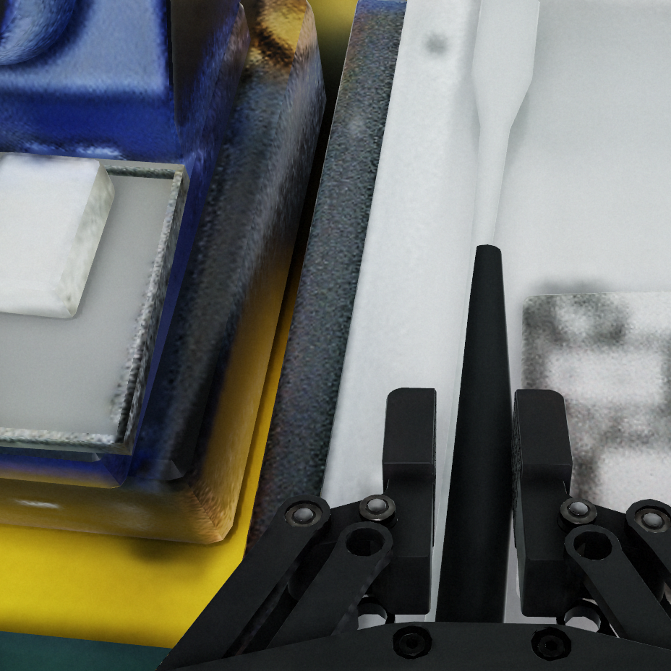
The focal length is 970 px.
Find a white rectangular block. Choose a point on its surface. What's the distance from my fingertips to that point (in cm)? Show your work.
Where the fingertips would meet: pixel (474, 433), depth ≈ 16.1 cm
White rectangular block: pixel (63, 219), depth ≈ 19.2 cm
Ahead = object depth - fingertip depth = 19.2 - 16.1 = 3.1 cm
Right of the fingertips ≈ -8.0 cm
Down from the fingertips ≈ -3.9 cm
Distance = √(ahead² + right² + down²) = √(3.1² + (-8.0)² + (-3.9)²) = 9.4 cm
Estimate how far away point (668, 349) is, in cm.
19.5
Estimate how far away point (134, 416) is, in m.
0.183
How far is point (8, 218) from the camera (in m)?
0.192
